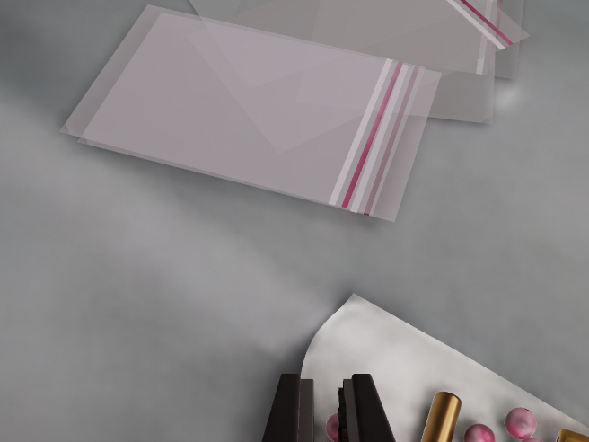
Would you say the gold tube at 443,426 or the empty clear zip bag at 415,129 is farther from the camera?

Probably the empty clear zip bag.

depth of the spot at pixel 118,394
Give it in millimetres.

Its depth is about 213 mm.

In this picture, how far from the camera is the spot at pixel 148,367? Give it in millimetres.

Around 217 mm.

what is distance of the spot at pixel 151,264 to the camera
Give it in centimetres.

23.7 cm.

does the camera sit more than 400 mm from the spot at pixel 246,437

no

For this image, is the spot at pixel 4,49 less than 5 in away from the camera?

no

